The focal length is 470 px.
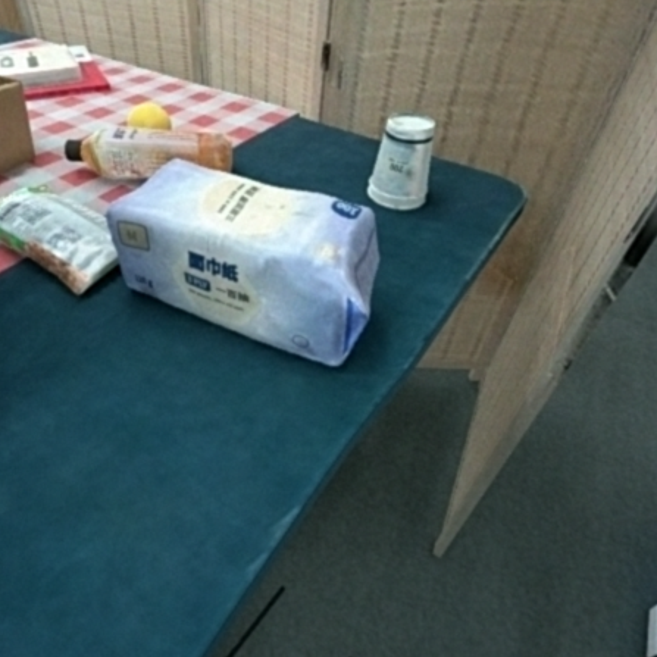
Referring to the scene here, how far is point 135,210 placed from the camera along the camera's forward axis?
1.157ft

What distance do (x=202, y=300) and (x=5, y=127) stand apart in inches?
15.97

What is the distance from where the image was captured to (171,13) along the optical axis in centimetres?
97.9

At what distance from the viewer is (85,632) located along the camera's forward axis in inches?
10.32

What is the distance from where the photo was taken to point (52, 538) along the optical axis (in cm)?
28.6

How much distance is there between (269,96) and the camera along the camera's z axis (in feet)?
2.894

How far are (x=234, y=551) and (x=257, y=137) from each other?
0.580 metres

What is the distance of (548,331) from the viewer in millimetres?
713

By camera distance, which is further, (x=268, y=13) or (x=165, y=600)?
(x=268, y=13)

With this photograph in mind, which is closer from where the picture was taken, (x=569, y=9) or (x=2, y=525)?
(x=2, y=525)

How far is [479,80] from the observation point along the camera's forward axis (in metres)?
0.757

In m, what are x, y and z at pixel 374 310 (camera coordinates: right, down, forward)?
(0.039, -0.022, 0.447)

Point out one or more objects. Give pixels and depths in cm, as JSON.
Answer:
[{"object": "snack bag", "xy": [46, 235], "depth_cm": 42.2}, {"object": "tissue pack", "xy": [252, 282], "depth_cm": 36.0}, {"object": "red flat booklet", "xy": [91, 80], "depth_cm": 77.1}]

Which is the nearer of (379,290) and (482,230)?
(379,290)

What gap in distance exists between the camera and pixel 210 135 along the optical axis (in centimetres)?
55.2

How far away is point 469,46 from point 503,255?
467mm

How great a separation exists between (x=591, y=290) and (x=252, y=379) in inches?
16.01

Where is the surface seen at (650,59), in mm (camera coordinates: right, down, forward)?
(450, -384, 655)
